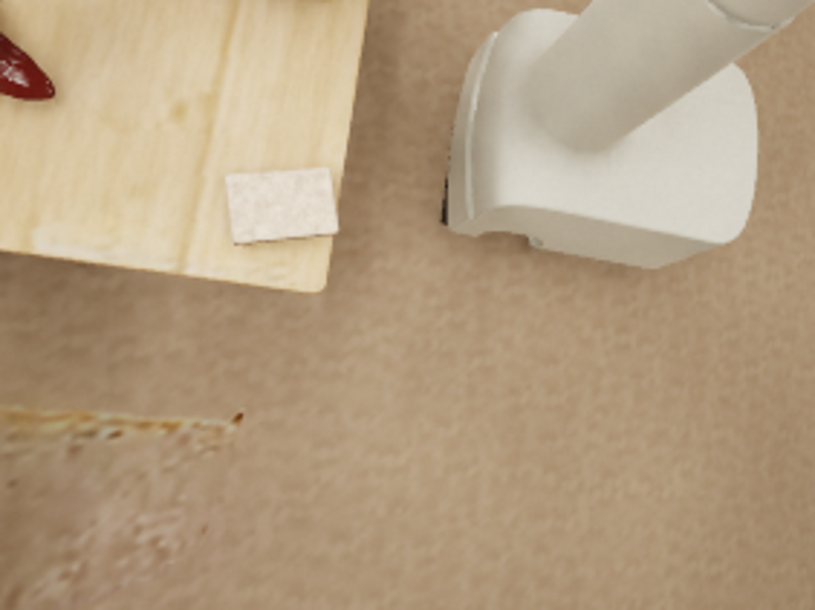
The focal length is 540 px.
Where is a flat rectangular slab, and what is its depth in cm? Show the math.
Position in the image: (287, 195)
Edges: (228, 210), (335, 199)
Size in pixels = sqrt((335 - 228)**2 + (210 - 199)**2) = 108 px
Actual size ~ 10.5 cm
Distance from the camera = focal length * actual size / size in pixels = 540 * 10.5 / 108 = 52.5 cm
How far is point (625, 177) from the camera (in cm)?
89.7
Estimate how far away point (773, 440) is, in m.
1.27
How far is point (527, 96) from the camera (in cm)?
82.2
